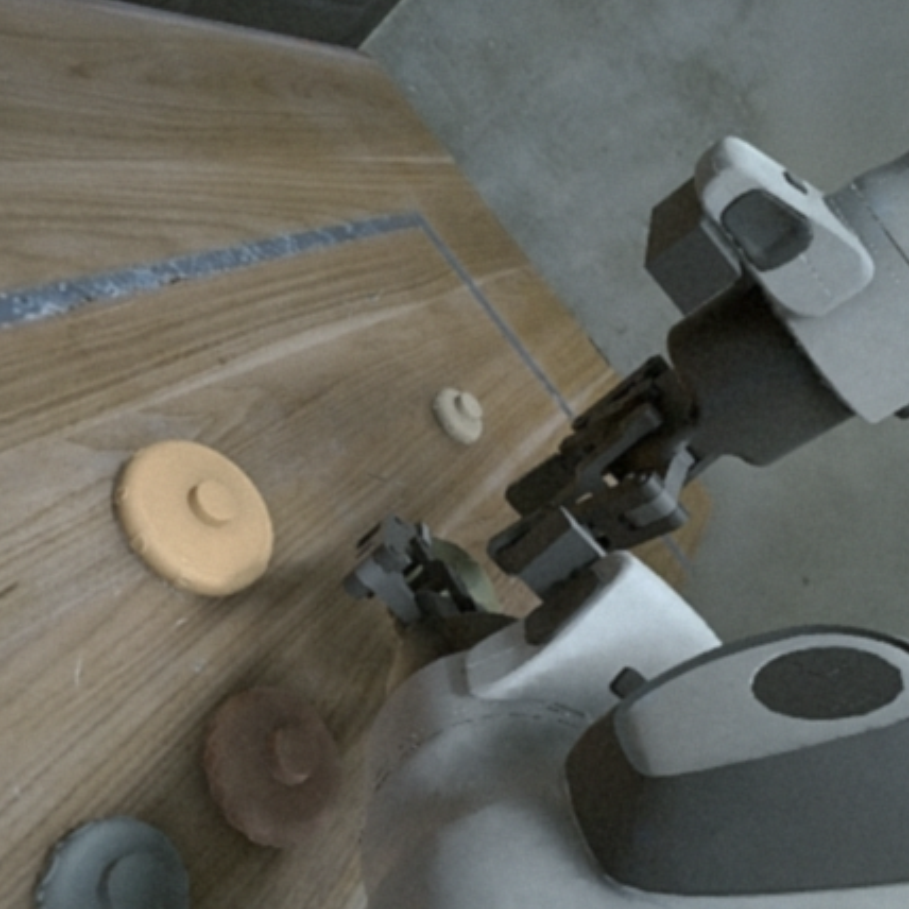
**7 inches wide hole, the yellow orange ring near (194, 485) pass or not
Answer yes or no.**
Yes

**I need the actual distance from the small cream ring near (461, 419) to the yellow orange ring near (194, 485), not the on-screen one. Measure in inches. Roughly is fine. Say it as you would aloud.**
Twelve inches

